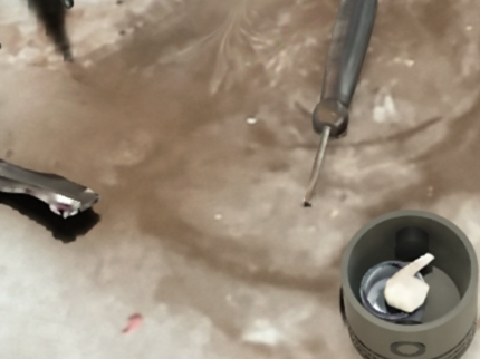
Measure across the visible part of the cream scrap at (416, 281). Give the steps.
Real size ≈ 1.7 cm
Edge pixels: (394, 274), (429, 286)
Size in pixels = √((429 - 394)² + (286 - 274)²) = 37 px
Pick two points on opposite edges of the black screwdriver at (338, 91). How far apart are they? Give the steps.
Real size ≈ 1.7 cm
Edge pixels: (321, 87), (353, 95)
Size in pixels = √((353 - 321)² + (95 - 87)²) = 33 px
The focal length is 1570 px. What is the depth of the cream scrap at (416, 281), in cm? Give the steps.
Distance from the camera = focal length × real size / size in pixels = 1570 × 1.7 / 37 = 72.1 cm
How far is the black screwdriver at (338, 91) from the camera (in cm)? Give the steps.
Distance from the camera = focal length × real size / size in pixels = 1570 × 1.7 / 33 = 80.9 cm
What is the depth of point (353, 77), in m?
0.794
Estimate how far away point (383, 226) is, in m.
0.715
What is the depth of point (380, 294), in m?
0.729
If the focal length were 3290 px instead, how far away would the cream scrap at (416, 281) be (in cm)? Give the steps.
Distance from the camera = focal length × real size / size in pixels = 3290 × 1.7 / 37 = 151.2 cm
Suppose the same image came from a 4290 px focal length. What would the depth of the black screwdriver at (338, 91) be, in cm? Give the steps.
Distance from the camera = focal length × real size / size in pixels = 4290 × 1.7 / 33 = 221.0 cm
